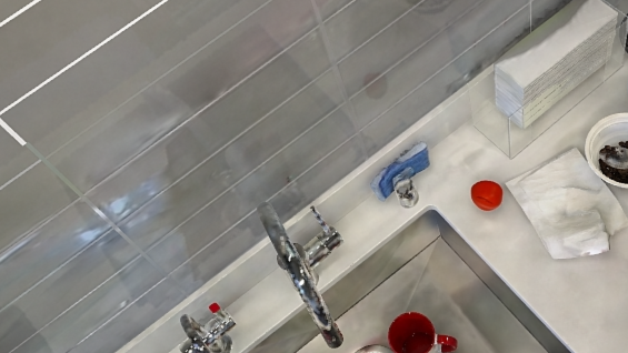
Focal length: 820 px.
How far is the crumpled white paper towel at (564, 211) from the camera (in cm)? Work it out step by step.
Physical size ≈ 15.7 cm
Edges: (535, 230), (606, 185)
Size in pixels = √((606 − 535)² + (230 − 185)²) = 84 px
Distance = focal length × physical size ÷ size in pixels = 820 × 15.7 ÷ 84 = 153.3 cm
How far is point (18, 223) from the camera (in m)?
1.065
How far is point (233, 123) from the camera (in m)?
1.205
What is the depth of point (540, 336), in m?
1.526
